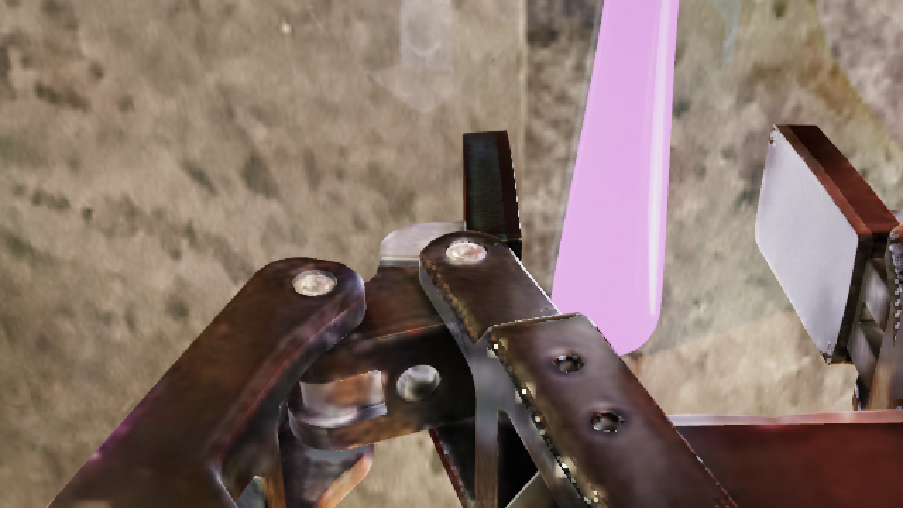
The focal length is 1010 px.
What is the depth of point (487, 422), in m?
0.104
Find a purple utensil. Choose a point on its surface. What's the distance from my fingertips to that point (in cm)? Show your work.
Where the fingertips would meet: at (629, 181), depth ≈ 16.9 cm
Purple utensil: at (610, 292), depth ≈ 20.1 cm
Forward = object depth - fingertip depth = 20.1 - 16.9 = 3.2 cm
Right of the fingertips ≈ 0.2 cm
Down from the fingertips ≈ 2.0 cm
Total distance = √(forward² + right² + down²) = √(3.2² + 0.2² + 2.0²) = 3.8 cm
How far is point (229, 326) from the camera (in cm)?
10.9
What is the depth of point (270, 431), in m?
0.102
